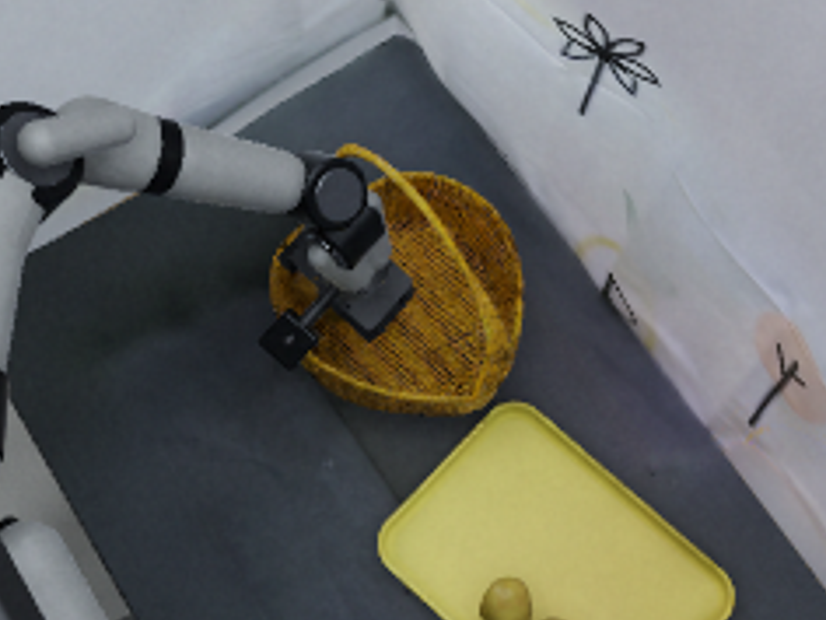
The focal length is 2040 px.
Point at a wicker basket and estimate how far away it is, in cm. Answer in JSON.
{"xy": [491, 331], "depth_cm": 184.9}
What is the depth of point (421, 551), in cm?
197.8
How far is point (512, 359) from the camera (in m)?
1.98
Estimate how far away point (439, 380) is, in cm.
205.3
